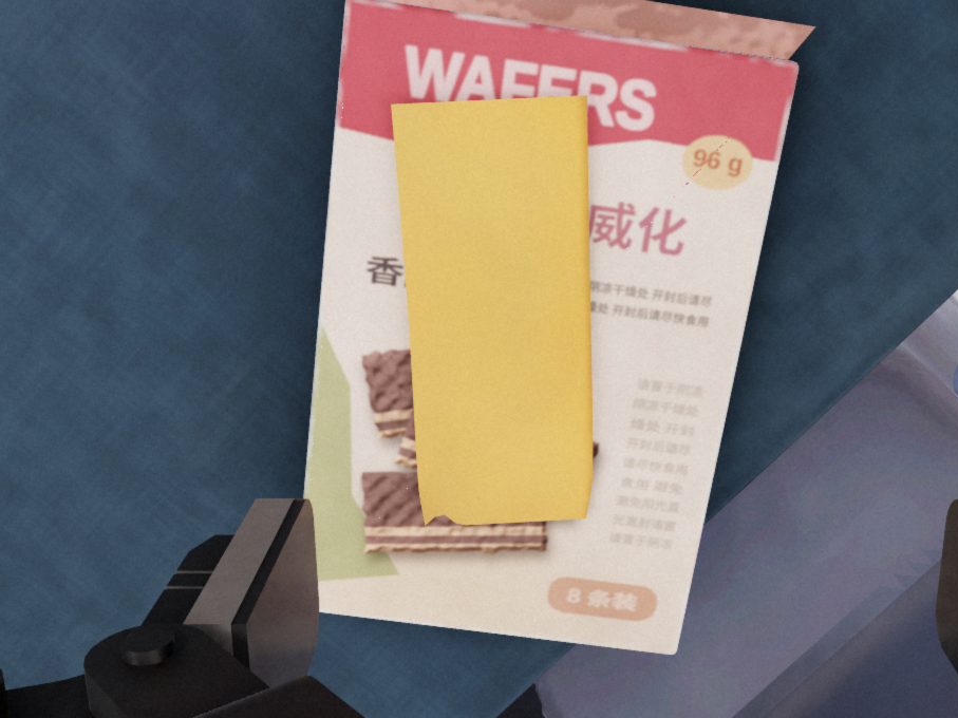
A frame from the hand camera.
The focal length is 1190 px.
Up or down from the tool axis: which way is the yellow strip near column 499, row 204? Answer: up
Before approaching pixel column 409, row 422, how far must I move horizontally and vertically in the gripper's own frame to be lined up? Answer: left 44 mm, down 25 mm
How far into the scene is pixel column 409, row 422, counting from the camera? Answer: ~293 mm
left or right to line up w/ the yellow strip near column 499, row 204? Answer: left
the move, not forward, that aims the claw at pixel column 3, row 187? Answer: left 149 mm, up 29 mm
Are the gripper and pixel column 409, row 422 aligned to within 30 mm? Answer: no
